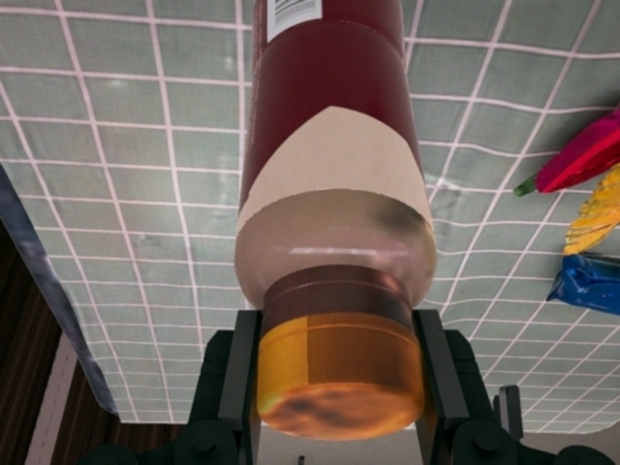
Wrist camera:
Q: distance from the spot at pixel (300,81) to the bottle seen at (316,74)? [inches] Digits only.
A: 0.2
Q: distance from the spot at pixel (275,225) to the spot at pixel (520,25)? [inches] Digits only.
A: 9.5
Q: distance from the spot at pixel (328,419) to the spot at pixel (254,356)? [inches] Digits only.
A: 0.9
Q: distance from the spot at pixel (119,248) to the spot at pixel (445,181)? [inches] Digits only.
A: 10.6
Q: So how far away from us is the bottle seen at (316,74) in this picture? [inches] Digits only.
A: 6.6
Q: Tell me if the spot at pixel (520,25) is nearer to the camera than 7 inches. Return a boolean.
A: False
